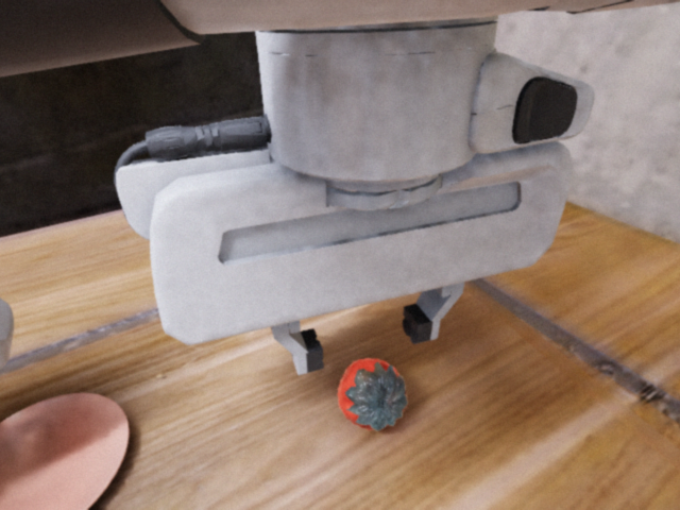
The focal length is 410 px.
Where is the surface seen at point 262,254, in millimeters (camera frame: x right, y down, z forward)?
(-32, 0, 169)

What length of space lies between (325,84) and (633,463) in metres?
0.269

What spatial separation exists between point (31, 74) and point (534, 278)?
58.8cm

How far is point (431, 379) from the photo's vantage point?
0.293 metres

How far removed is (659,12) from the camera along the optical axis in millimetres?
403

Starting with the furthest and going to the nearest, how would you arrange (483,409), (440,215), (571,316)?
(571,316) → (483,409) → (440,215)

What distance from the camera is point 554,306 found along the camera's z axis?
1.178ft

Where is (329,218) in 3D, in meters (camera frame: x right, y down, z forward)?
(-0.004, -0.015, 0.172)

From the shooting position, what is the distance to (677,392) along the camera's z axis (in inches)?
11.10

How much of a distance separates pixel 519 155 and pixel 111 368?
0.311 m

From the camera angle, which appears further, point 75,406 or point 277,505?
point 75,406

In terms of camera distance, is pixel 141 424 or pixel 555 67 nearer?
pixel 141 424

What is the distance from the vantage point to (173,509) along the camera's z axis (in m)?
0.220

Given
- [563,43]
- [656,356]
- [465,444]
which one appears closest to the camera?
[465,444]

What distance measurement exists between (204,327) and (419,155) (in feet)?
0.370

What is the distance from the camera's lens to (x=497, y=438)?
0.255 meters

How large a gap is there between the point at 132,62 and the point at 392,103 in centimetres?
51.7

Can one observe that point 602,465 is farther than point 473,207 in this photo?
Yes

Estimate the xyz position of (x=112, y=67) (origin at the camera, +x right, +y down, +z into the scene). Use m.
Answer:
(-0.286, -0.235, 0.501)

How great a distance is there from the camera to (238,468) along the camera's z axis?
9.42 inches

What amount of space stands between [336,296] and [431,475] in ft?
0.418

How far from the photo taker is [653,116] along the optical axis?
430 millimetres

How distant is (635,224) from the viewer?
47.3 cm
